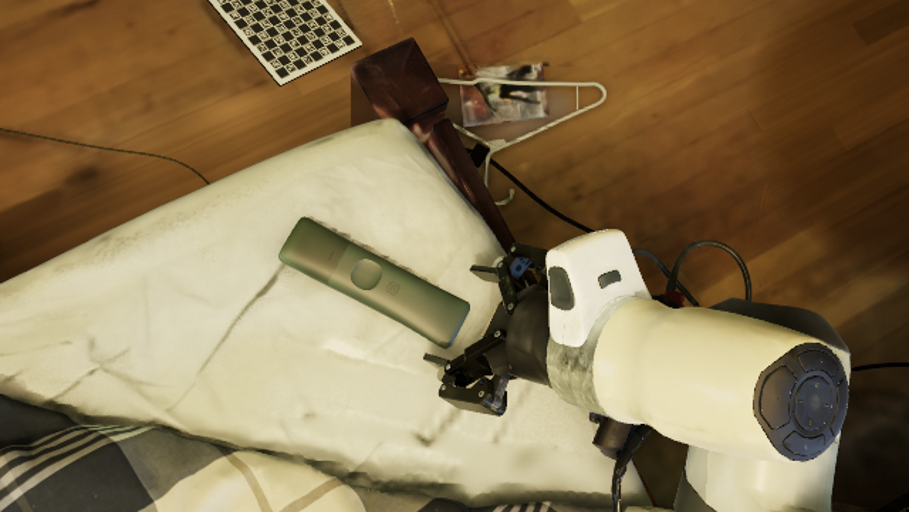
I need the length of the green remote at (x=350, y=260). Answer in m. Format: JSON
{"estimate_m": 0.185}
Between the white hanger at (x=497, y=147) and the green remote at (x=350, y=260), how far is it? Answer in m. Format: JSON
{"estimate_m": 0.779}
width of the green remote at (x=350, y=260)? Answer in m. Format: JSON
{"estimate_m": 0.047}
